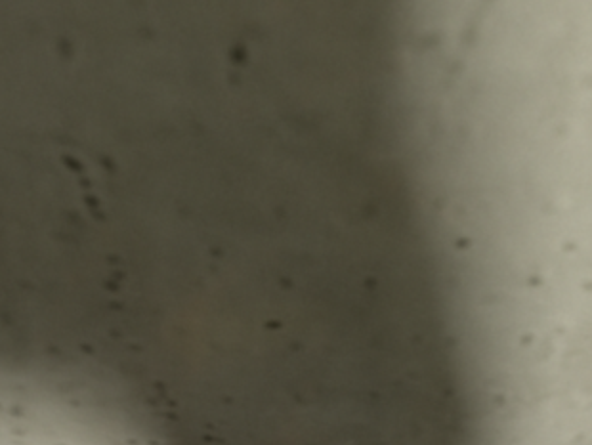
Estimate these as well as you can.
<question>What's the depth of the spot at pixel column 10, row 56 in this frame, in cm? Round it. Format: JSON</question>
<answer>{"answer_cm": 9}</answer>
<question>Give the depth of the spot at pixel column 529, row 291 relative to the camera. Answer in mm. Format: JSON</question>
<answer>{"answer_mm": 105}</answer>
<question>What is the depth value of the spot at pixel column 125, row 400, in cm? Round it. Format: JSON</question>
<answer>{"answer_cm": 13}</answer>
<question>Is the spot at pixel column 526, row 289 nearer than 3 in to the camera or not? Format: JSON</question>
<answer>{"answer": false}</answer>
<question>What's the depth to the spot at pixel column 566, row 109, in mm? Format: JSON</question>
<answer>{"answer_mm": 86}</answer>
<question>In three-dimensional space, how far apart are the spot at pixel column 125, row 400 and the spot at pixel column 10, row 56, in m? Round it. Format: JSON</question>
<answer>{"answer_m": 0.06}</answer>
